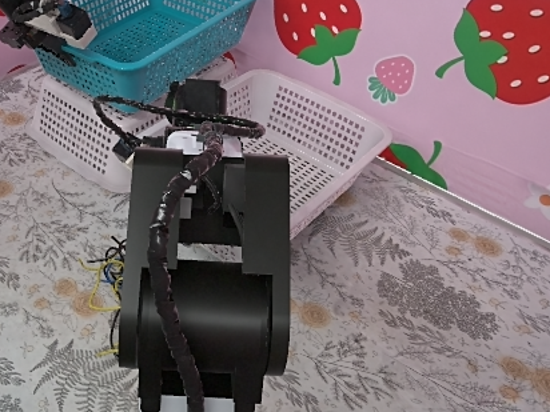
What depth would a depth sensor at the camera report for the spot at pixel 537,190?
1012 mm
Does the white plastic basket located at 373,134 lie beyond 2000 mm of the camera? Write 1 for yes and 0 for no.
0
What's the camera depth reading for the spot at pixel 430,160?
1089 mm
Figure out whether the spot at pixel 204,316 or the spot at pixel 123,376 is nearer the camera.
The spot at pixel 204,316
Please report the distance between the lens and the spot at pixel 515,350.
861 mm
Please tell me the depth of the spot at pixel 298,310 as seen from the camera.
854 mm
